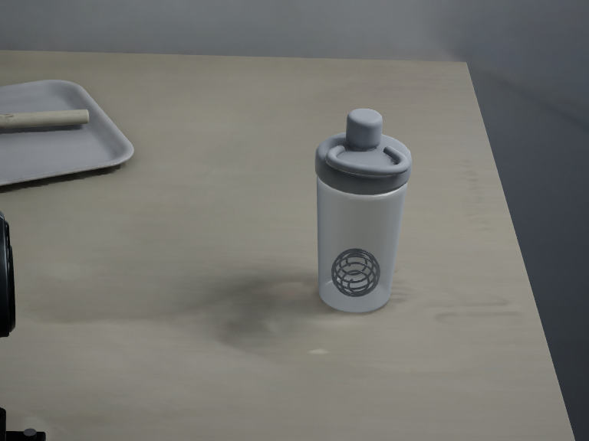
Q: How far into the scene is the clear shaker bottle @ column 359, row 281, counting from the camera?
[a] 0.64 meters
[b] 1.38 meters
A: b
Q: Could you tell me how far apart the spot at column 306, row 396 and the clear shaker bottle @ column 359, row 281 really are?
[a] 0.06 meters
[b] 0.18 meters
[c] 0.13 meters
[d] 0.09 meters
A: c
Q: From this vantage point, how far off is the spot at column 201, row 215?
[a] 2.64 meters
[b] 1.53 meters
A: b
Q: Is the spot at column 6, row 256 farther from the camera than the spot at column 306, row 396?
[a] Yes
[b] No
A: b
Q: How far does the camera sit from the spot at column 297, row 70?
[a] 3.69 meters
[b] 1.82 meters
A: b
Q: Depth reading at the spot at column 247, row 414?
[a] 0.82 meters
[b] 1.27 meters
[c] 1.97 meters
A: b
